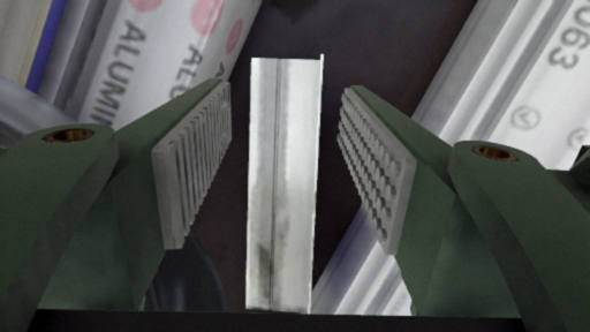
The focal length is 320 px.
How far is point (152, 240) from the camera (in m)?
0.058
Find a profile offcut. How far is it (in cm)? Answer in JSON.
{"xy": [294, 182], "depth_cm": 14.3}
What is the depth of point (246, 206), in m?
0.196
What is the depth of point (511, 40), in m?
0.126
